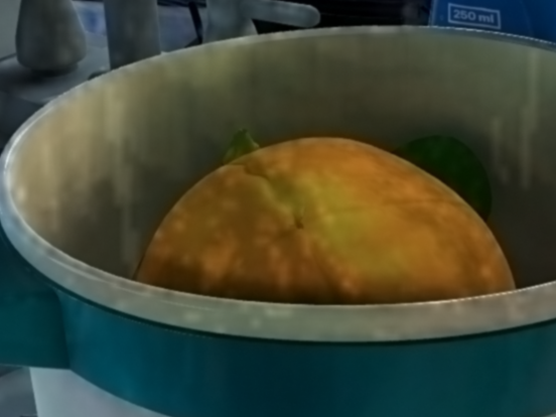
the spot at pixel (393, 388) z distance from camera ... 155mm.
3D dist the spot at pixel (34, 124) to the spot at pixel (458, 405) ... 102mm.
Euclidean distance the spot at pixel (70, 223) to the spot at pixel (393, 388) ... 101mm.
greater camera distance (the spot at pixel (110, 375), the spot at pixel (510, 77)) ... The spot at pixel (510, 77).
